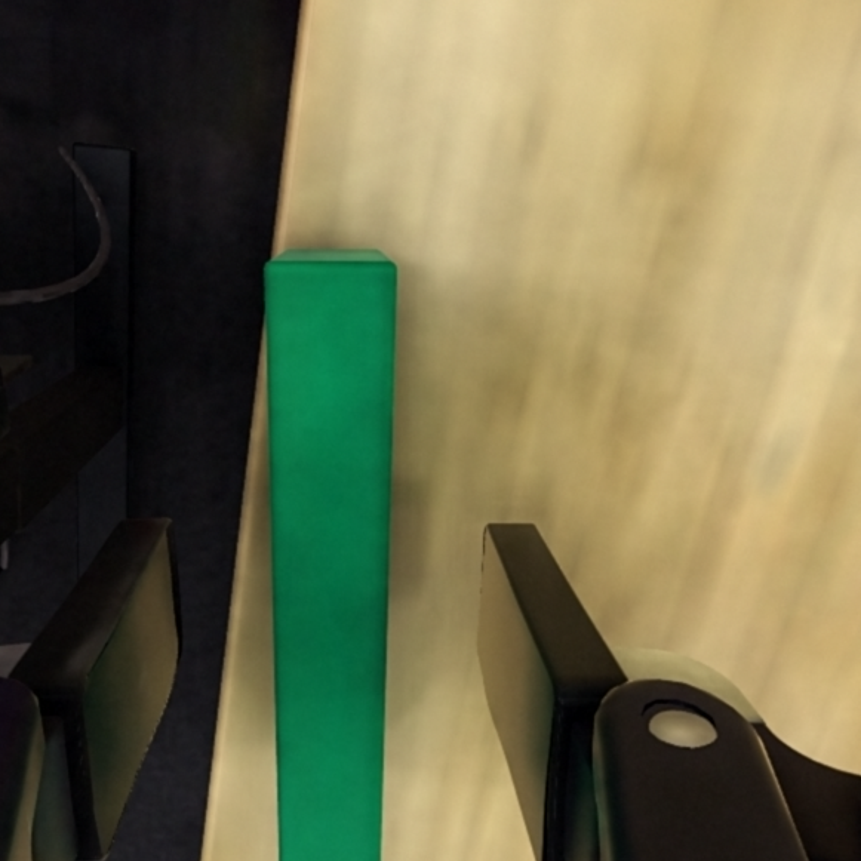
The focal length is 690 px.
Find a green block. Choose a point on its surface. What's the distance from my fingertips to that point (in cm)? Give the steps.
Where the fingertips would meet: at (328, 580), depth ≈ 10.2 cm
Green block: at (343, 389), depth ≈ 8.0 cm
Forward = object depth − fingertip depth = 8.0 − 10.2 = -2.2 cm
Right of the fingertips ≈ 0.2 cm
Down from the fingertips ≈ -2.7 cm
Distance = √(forward² + right² + down²) = √((-2.2)² + 0.2² + (-2.7)²) = 3.5 cm
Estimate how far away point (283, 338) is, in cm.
7.8
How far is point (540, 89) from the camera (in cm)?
9.8
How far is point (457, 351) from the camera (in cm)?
10.8
